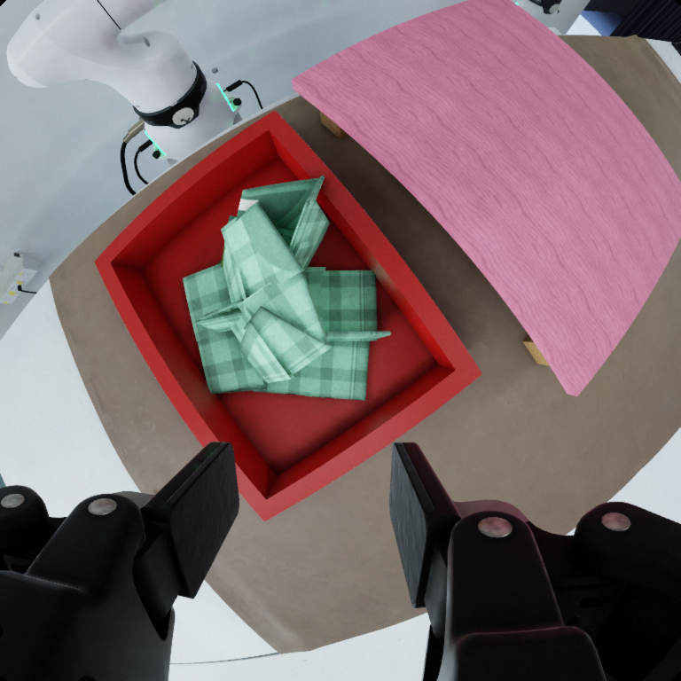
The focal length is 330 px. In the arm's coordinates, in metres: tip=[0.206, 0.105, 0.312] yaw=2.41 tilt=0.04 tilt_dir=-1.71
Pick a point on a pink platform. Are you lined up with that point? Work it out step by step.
Pink platform: at (588, 247)
Going straight down, the gripper lands at: (340, 364)
Gap right in the picture ≈ 0.284 m
Gap up in the picture ≈ 0.136 m
Picture right, in the arm's axes = (cos(yaw), sin(yaw)) = (cos(2.41), sin(2.41)) = (-0.744, 0.668)
Picture up, in the arm's axes = (-sin(yaw), cos(yaw)) = (-0.668, -0.744)
Move = gap right * picture right + gap up * picture up = 0.284 * (-0.744, 0.668) + 0.136 * (-0.668, -0.744) = (-0.302, 0.089) m
Goal = tip + move = (0.206, 0.105) + (-0.302, 0.089) = (-0.096, 0.194) m
Length of the move = sqrt((-0.302)^2 + 0.089^2) = 0.315 m
Lined up (within 0.02 m)? 0.315 >= 0.02, so no
